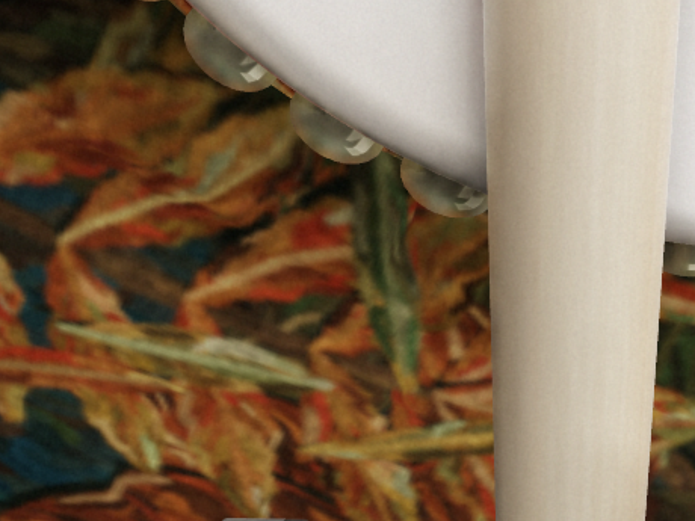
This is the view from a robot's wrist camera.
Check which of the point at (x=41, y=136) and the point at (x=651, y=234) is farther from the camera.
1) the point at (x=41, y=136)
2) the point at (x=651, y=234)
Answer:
1
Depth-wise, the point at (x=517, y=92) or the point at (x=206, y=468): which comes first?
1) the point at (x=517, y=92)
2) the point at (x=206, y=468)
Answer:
1
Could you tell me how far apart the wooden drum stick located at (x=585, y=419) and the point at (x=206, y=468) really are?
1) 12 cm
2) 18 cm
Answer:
2
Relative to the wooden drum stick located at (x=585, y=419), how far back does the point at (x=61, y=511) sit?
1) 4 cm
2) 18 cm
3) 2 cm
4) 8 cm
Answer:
2
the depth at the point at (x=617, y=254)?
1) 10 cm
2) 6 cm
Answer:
1
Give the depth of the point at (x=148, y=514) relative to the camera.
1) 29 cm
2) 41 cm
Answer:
1
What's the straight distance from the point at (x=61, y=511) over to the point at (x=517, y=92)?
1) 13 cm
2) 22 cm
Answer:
2
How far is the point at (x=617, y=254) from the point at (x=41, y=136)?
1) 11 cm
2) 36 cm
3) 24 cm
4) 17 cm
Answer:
4
